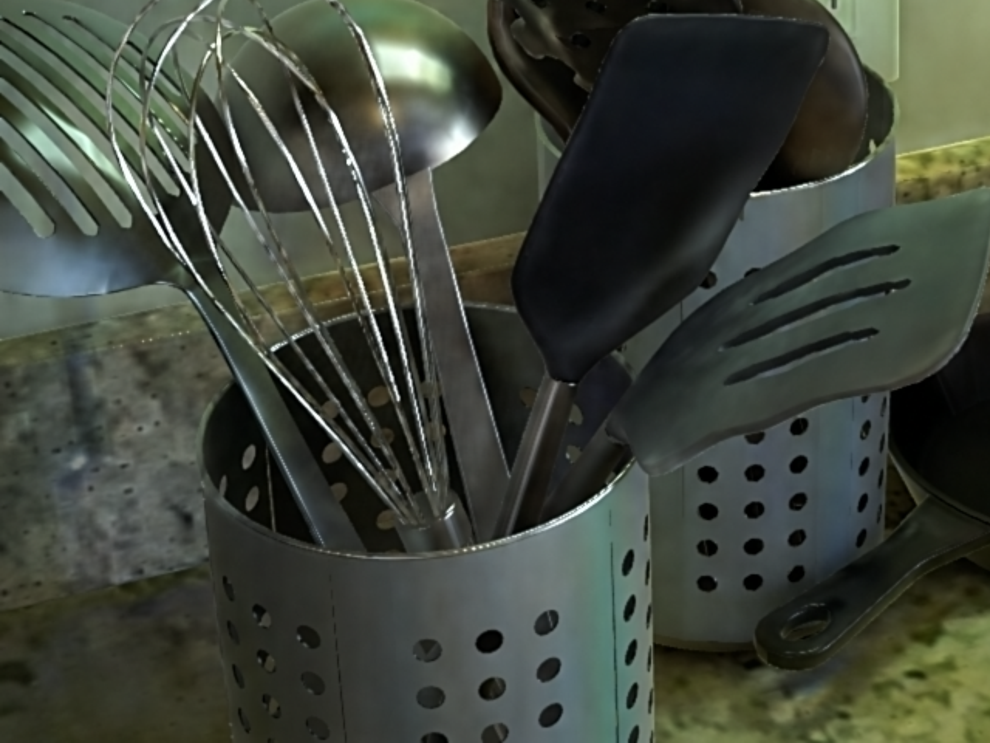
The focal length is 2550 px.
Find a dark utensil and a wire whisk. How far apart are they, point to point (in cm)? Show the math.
Dark utensil: pixel (616, 206), depth ≈ 65.8 cm
Wire whisk: pixel (421, 523), depth ≈ 72.0 cm
Difference across the image ≈ 10.6 cm
Depth difference = 72.0 - 65.8 = 6.2 cm
Distance = √(difference across the image² + depth difference²) = √(10.6² + 6.2²) = 12.3 cm
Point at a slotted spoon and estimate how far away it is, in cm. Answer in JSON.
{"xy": [34, 257], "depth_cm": 67.1}
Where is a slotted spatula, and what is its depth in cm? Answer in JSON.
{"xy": [936, 274], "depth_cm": 61.7}
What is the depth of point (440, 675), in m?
0.646
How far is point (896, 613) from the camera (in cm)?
88.8
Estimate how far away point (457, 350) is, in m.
0.732
